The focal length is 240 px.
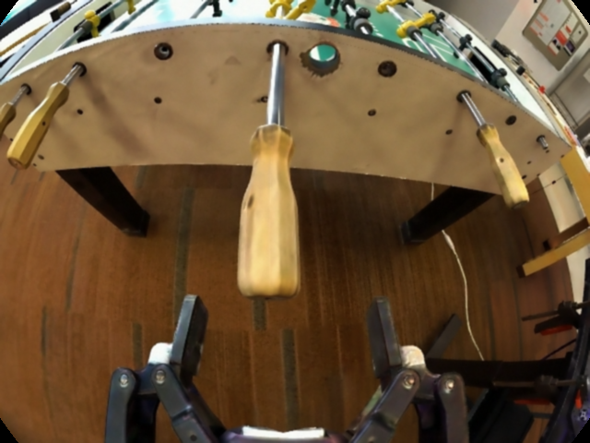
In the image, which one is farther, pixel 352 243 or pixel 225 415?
pixel 352 243

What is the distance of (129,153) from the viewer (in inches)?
15.98

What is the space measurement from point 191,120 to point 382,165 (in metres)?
0.38

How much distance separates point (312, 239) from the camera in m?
1.05

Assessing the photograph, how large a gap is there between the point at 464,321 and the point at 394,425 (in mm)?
1327

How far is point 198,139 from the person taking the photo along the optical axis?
39.8cm

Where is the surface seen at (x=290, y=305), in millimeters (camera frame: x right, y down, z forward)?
(-16, 328, 922)

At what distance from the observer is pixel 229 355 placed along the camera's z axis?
0.81 metres

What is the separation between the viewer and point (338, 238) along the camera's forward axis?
3.499ft

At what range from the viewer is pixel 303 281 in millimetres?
967

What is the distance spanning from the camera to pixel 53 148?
1.098 ft

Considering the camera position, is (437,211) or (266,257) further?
(437,211)

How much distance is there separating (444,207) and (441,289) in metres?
0.48

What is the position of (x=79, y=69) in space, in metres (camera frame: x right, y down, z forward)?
(-0.309, -0.218, 0.203)

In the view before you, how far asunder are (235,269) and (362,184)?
29.37 inches

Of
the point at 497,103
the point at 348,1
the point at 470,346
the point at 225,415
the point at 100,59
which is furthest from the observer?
the point at 470,346

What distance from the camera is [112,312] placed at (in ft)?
2.54

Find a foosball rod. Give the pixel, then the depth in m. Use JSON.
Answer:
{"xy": [512, 188], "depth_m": 0.213}
